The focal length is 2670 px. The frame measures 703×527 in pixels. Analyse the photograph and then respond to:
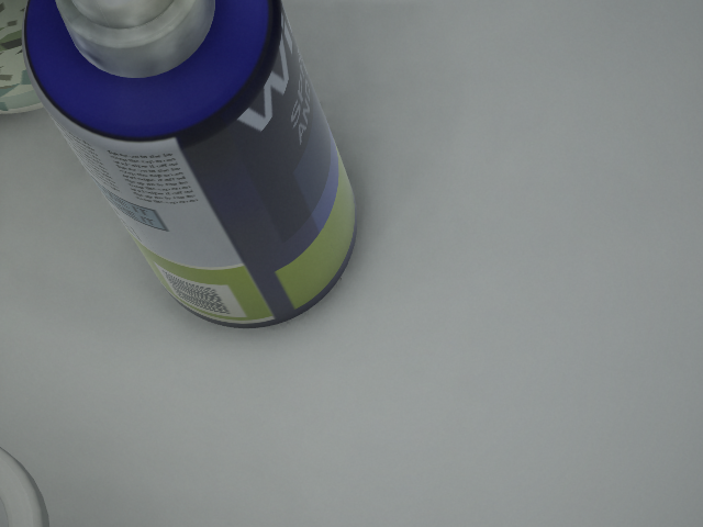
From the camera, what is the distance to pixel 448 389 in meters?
0.62

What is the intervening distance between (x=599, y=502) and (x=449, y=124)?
3.89 inches

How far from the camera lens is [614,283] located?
2.049 ft

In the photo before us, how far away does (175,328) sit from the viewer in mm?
634

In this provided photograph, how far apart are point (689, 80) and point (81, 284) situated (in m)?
0.15

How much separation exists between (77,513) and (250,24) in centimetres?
16.5

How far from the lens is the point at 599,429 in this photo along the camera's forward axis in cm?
61.5

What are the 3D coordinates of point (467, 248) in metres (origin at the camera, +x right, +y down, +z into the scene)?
(0.027, -0.004, 0.631)

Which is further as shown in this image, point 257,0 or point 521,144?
point 521,144

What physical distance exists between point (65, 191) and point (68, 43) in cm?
14.7

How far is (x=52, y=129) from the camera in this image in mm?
652

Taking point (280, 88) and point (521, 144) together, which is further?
point (521, 144)

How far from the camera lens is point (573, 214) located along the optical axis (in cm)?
63.1

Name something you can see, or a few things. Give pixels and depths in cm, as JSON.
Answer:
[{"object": "spray bottle", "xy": [203, 209], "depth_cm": 54.0}]

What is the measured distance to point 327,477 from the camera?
24.38 inches

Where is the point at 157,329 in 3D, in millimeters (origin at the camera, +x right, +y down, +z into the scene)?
(-46, 16, 634)

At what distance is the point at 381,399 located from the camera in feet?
2.04

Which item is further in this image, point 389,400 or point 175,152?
point 389,400
